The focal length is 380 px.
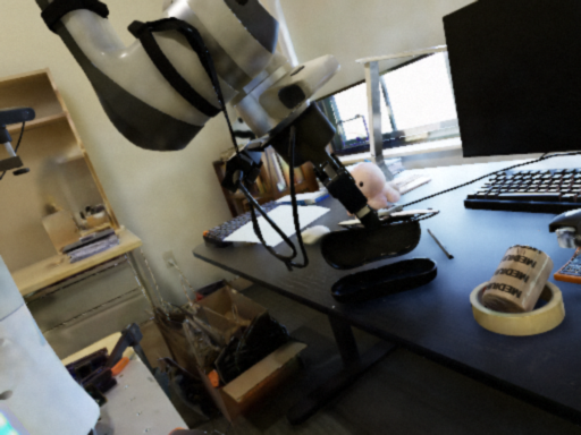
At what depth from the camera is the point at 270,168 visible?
2.071 m

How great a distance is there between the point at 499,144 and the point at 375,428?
0.986 m

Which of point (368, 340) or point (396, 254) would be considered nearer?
point (396, 254)

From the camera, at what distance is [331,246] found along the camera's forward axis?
0.678 m

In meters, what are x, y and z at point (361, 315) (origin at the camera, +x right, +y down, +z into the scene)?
(0.104, 0.144, 0.564)

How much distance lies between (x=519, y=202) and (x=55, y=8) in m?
0.761

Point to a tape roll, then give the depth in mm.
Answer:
(496, 321), 428 mm

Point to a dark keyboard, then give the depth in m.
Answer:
(211, 240), 1.240 m

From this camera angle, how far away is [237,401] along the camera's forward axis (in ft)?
4.846

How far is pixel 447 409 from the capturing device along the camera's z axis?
1.251 meters

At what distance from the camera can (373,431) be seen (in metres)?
1.264

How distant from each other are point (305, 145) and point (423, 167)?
3.938ft

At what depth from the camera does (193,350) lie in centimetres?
171.7

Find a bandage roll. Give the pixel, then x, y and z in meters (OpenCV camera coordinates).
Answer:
[514, 278], at (0.251, 0.068, 0.430)

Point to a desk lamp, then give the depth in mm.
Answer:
(375, 91), 1152 mm

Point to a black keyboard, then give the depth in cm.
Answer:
(561, 186), 69.3 cm

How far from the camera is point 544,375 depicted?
360mm

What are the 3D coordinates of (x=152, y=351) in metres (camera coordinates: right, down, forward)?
(-0.667, 0.650, 1.858)

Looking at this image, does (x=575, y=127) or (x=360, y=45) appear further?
(x=360, y=45)

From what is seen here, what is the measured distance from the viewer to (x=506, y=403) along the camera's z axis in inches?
47.26

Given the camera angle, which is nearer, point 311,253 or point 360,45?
point 311,253

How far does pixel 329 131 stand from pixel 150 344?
5.662 feet
